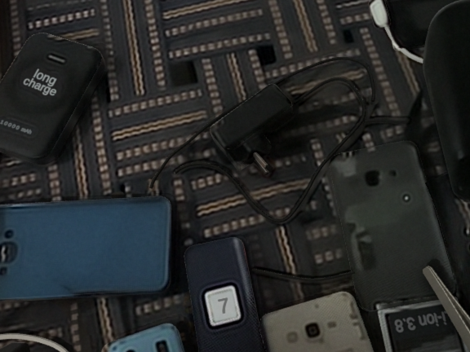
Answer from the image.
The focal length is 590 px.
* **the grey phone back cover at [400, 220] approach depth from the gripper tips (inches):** 11.8
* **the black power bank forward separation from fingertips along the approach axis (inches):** 14.6
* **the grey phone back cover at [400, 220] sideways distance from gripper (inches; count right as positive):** +3.4
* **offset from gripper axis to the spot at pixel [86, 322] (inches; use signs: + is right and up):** -5.6, -7.4
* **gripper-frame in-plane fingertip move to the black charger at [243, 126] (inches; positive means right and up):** -1.3, -2.7
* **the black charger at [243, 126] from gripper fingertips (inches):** 14.0
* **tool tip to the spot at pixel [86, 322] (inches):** 13.8
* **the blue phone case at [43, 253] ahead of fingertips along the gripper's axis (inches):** 11.2
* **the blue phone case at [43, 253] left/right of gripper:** left
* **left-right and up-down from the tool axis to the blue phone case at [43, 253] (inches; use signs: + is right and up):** -7.0, -5.8
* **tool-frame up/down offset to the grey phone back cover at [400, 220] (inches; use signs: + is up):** -4.8
